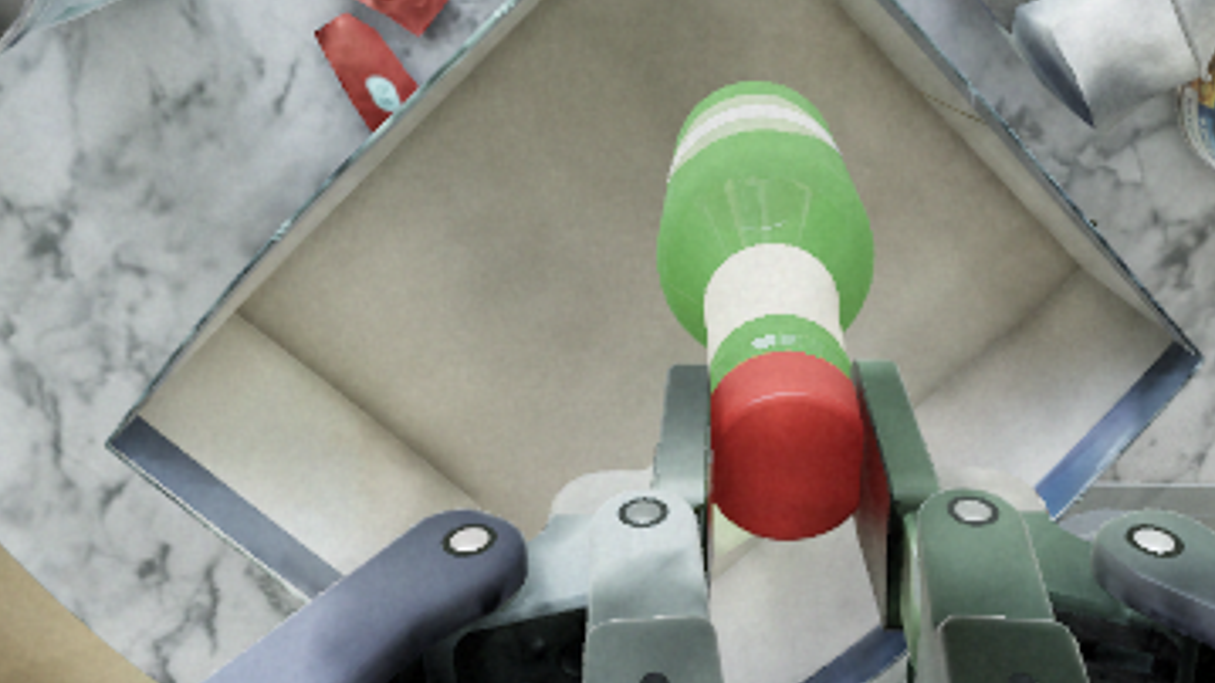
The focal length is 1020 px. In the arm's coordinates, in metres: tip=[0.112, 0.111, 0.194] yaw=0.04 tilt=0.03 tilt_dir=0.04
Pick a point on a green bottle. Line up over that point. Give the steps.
Green bottle: pixel (746, 204)
Spot straight below the gripper: (735, 152)
Error right in the image ≈ -0.002 m
Error up in the image ≈ 0.017 m, ignoring height (the point only appears below the landing spot because of the viewpoint)
Image right, in the arm's axes = (cos(yaw), sin(yaw)) = (cos(0.04), sin(0.04)) = (0.999, 0.040)
Image up, in the arm's axes = (-sin(yaw), cos(yaw)) = (-0.040, 0.999)
Move = error right · image right + error up · image up = -0.002 · (0.999, 0.040) + 0.017 · (-0.040, 0.999) = (-0.003, 0.017) m
Goal = tip + move = (0.112, 0.111) + (-0.003, 0.017) = (0.109, 0.128) m
Distance to move = √((-0.003)² + 0.017²) = 0.017 m
Lined up already (within 0.02 m)? 0.017 < 0.02, so yes
